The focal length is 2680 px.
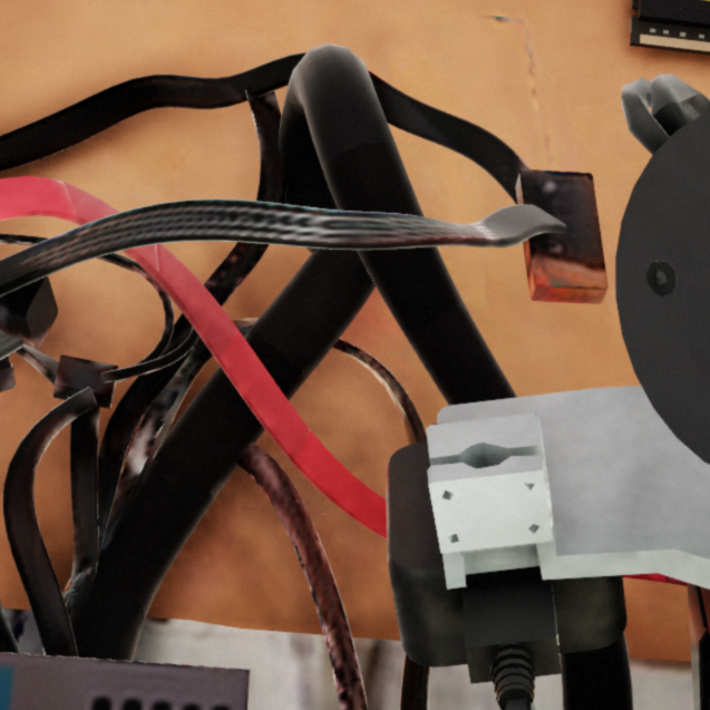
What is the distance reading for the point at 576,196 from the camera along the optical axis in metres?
0.54

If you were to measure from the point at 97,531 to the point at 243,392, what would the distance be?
0.170 feet

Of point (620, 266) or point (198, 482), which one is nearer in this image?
point (620, 266)

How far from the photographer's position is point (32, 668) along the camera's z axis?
1.478ft

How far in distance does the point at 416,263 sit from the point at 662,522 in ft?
0.41

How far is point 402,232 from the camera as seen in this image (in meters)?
0.47

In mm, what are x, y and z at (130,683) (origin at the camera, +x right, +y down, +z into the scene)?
(-38, 55, 451)

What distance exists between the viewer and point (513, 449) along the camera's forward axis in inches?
17.85

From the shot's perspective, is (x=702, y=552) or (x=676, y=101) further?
(x=702, y=552)

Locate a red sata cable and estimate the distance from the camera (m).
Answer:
(318, 459), 0.592 m

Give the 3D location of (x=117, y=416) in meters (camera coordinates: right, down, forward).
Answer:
(-0.055, 0.014, 0.615)

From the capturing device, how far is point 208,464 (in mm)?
611

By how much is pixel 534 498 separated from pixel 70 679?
8.4 centimetres

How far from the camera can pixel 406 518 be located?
493mm

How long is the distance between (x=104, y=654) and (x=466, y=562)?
13.3cm

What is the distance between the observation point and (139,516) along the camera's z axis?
0.60 m

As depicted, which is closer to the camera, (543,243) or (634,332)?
(634,332)

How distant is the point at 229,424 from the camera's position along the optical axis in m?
0.61
